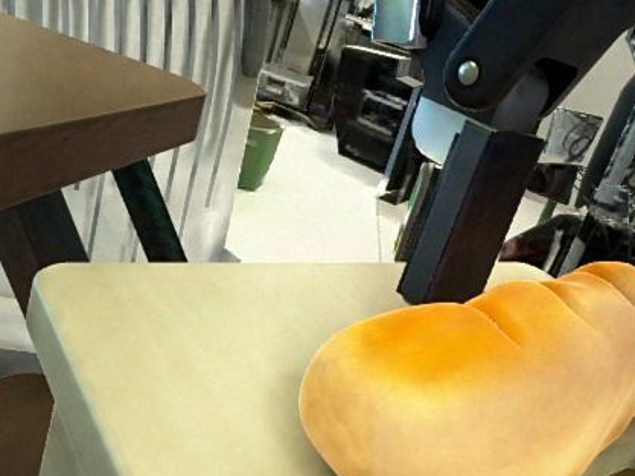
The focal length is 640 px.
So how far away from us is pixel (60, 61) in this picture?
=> 7.2 inches
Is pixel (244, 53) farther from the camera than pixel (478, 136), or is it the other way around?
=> Pixel (244, 53)
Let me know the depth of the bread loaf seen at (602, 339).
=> 3.6 inches
